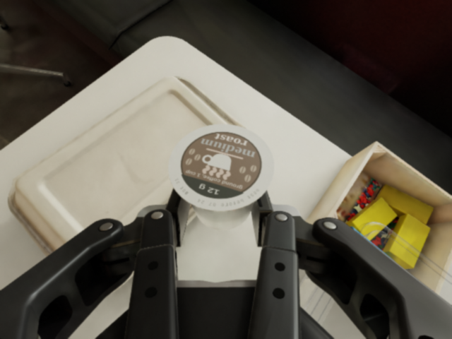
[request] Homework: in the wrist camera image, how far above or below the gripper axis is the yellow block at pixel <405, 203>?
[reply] 10.2 cm down
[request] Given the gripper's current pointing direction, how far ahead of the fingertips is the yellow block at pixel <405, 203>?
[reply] 13.6 cm
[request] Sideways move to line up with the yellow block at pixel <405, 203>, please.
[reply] 23.9 cm right
